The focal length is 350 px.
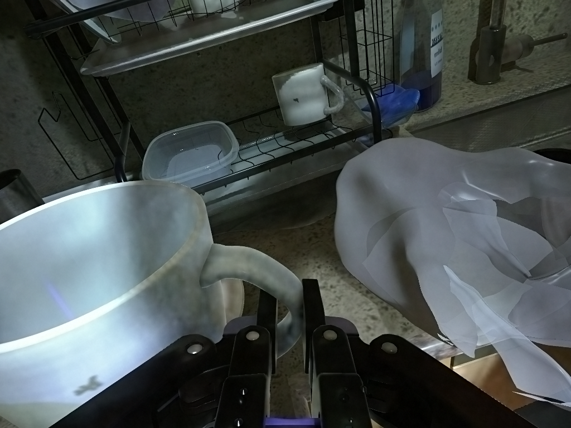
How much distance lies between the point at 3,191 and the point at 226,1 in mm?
383

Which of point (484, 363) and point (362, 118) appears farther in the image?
point (362, 118)

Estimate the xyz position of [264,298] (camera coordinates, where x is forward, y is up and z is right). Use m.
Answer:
(0.144, -0.035, -0.009)

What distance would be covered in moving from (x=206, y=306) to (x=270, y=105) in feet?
2.33

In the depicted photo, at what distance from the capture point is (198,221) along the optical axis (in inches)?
5.39

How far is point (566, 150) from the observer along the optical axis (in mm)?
546

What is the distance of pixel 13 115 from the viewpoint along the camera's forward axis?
27.61 inches

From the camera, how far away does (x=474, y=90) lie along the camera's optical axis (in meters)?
0.79

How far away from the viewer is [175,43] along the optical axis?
1.843 feet

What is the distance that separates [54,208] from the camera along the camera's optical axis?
0.18m

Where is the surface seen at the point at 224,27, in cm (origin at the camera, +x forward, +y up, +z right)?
(57.9, 30.8, -10.0)

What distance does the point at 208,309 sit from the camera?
0.466 ft

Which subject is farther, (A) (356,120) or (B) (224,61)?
(A) (356,120)

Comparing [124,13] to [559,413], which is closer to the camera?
[559,413]

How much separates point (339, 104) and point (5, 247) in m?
0.58

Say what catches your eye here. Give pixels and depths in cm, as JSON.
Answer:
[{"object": "black dish rack", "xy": [356, 95], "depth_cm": 76.2}, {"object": "white cup", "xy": [296, 89], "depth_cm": 63.6}, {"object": "white plastic bag", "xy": [461, 279], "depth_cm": 40.6}]

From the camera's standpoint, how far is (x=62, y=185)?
0.80 meters

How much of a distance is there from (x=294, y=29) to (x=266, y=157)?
269mm
